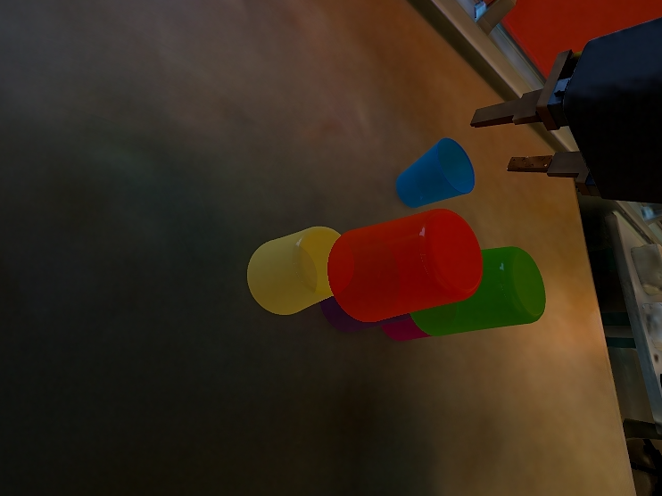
**Question:** Give me the depth of the red-orange plastic cup seen at (450, 261).
**Answer:** approx. 0.154 m

**Question:** What's the depth of the blue plastic cup seen at (442, 166) in this frame?
**Answer:** approx. 0.399 m

**Question:** Could you estimate how far the yellow plastic cup seen at (299, 271) is from the camera?
**Answer:** approx. 0.201 m

**Question:** How much is the distance from the blue plastic cup seen at (442, 166) to the yellow plastic cup seen at (299, 271)?
**Answer:** approx. 0.310 m

